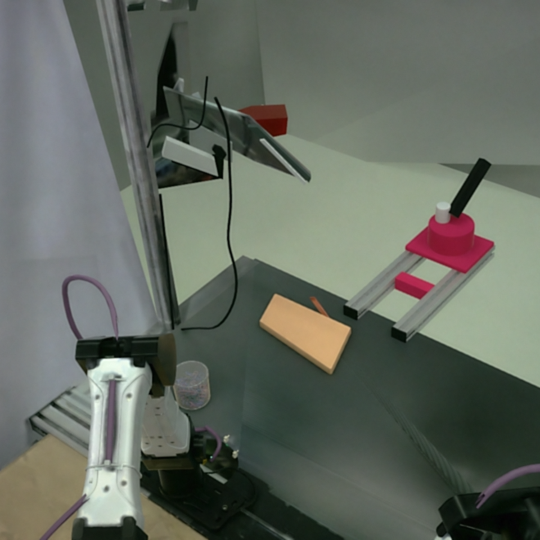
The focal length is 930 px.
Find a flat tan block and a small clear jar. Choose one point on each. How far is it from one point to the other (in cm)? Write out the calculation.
Flat tan block: at (288, 320), depth ~ 166.8 cm
Small clear jar: at (194, 397), depth ~ 150.7 cm
Difference in the image plane ~ 19.1 cm
Depth difference = 166.8 - 150.7 = 16.1 cm
Straight-line distance = sqrt(difference in the image plane**2 + depth difference**2) = sqrt(19.1**2 + 16.1**2) = 25.0 cm
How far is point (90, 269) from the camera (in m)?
1.527
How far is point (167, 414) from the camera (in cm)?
117.9
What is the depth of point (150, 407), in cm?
114.3
